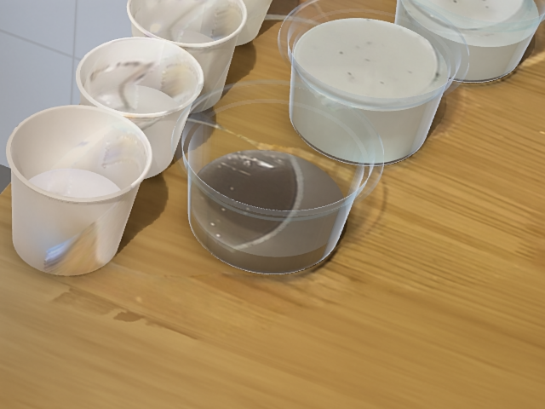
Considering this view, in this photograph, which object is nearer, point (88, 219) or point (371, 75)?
point (88, 219)

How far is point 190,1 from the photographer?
800 mm

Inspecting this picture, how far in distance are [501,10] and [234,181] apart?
0.216m

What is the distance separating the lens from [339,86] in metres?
0.755

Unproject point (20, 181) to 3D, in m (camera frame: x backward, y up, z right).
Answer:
(-0.662, 0.010, -0.114)

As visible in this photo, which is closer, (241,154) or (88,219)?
(88,219)

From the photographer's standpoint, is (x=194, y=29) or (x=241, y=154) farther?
(x=194, y=29)

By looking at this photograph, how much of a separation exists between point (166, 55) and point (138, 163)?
0.079 metres

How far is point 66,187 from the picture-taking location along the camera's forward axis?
705 mm

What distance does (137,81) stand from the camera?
0.760 metres

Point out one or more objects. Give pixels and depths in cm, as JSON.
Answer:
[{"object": "white cup", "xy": [64, 210], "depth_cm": 65.7}]

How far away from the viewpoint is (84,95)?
70.8cm

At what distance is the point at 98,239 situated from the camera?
0.676 m

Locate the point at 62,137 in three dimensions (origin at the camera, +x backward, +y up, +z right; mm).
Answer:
(-704, 32, -101)

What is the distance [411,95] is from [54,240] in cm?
20.6

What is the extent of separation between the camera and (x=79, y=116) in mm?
700

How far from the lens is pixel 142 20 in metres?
0.792

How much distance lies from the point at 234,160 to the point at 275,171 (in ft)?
0.071
